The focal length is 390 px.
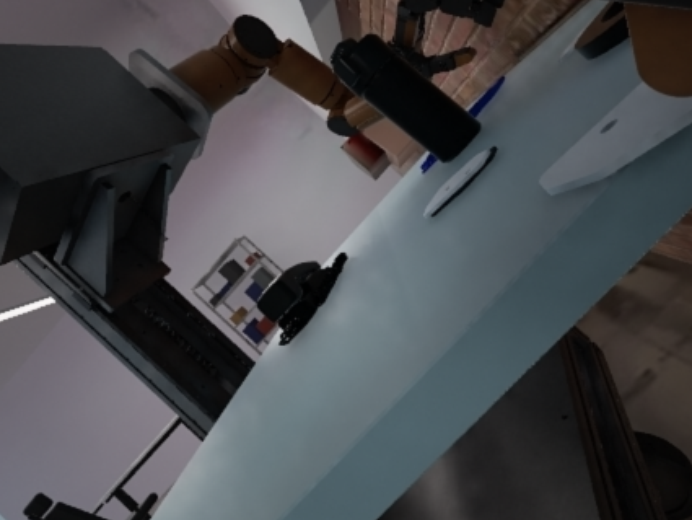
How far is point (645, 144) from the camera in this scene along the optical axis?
0.110 meters

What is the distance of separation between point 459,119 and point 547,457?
0.436 m

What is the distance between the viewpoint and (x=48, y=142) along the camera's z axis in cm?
51.3

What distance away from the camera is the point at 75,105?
22.97 inches

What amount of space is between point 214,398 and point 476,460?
45.6 centimetres

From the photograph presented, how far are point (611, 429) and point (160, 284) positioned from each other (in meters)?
0.788

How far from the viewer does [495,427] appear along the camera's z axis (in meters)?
0.649

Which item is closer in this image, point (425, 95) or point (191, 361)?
point (425, 95)

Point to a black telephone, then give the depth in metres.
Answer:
(274, 305), 0.488 metres

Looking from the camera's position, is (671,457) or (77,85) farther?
(671,457)

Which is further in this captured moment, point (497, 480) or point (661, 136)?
point (497, 480)

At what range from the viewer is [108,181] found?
0.562m

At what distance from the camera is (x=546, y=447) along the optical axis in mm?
544

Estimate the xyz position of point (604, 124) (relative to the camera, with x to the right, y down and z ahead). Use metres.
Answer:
(0.096, -0.051, 0.143)

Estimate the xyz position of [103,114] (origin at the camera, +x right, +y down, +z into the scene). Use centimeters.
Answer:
(-39.3, -23.9, 60.8)

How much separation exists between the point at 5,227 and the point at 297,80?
69.1cm

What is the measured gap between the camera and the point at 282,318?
0.503m

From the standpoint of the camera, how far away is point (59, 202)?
1.763 ft

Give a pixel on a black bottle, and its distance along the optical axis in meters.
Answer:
(455, 132), 0.481 meters
